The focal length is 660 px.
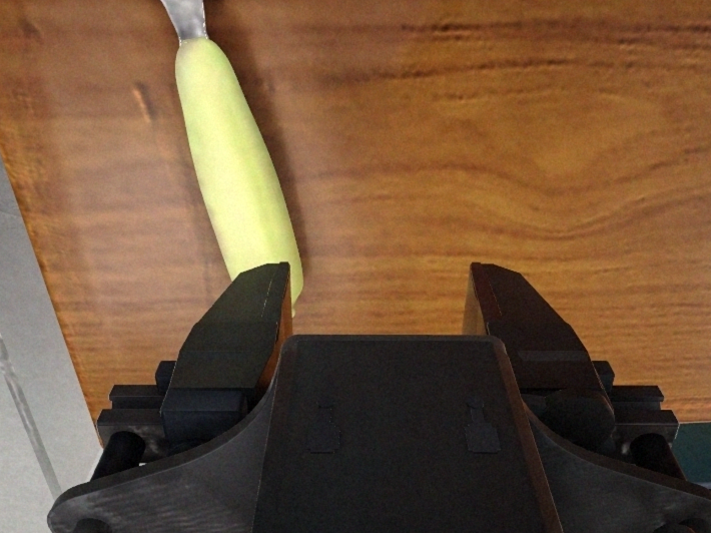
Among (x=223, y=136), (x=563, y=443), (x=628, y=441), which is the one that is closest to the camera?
(x=563, y=443)

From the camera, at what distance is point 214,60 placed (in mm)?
170

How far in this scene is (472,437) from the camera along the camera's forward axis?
0.222 ft

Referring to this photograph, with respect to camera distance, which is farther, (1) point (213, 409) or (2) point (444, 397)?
(1) point (213, 409)

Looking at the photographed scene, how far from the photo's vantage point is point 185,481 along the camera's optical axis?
0.313 ft

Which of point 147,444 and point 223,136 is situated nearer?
point 147,444

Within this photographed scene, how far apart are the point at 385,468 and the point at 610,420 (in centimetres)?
5.1

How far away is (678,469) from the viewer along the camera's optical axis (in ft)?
0.351

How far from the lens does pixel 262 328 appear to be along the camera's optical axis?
0.409ft

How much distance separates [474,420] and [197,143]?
0.133 meters

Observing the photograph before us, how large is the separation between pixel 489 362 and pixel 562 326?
0.052 meters

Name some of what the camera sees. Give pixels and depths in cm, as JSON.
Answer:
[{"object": "green-handled spoon", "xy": [266, 230], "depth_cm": 19.4}]

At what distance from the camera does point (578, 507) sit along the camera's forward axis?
0.321 feet

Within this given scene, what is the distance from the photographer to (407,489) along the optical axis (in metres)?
0.063

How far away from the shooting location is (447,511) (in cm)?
6.0

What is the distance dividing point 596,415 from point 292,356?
50 mm

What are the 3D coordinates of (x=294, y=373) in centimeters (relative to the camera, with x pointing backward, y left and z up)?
(-7.7, 0.7, -1.2)

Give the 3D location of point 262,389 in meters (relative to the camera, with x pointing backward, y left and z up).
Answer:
(-0.115, 0.016, -0.021)
